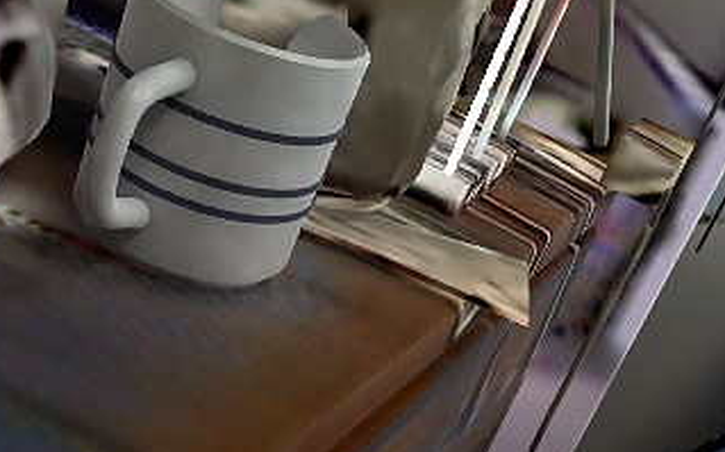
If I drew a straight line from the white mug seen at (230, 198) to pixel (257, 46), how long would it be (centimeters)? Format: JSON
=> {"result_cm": 5.3}
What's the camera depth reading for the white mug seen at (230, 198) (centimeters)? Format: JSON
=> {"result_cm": 40.8}
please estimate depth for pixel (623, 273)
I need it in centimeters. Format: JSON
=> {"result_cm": 59.0}
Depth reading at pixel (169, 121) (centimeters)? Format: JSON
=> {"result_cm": 39.8}
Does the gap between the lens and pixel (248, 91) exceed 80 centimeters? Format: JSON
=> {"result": false}
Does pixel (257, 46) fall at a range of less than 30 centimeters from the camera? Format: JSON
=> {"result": false}
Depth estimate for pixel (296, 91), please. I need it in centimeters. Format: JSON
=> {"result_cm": 39.7}
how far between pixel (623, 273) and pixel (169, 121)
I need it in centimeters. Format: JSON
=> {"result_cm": 27.3}
